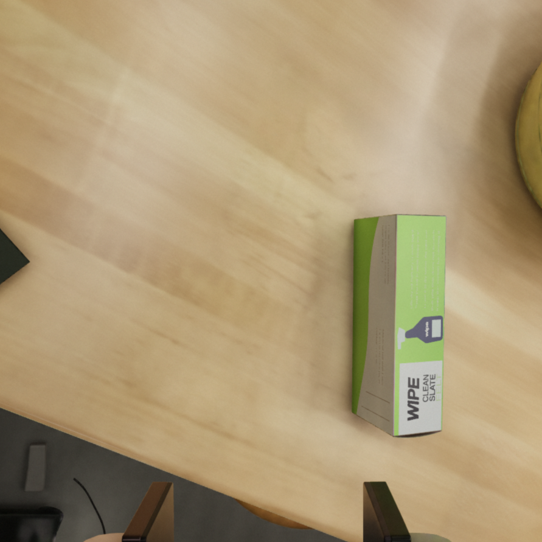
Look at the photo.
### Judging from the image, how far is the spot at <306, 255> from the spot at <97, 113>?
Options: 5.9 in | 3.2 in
5.9 in

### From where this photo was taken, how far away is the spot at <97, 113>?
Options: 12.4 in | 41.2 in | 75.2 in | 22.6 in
12.4 in

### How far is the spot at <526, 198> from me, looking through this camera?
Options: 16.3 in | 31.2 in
16.3 in

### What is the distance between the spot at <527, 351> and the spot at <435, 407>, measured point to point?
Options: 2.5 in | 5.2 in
5.2 in

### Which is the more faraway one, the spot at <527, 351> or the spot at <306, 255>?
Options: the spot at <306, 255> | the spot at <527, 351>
the spot at <527, 351>

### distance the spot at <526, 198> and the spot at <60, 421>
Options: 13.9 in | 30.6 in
13.9 in

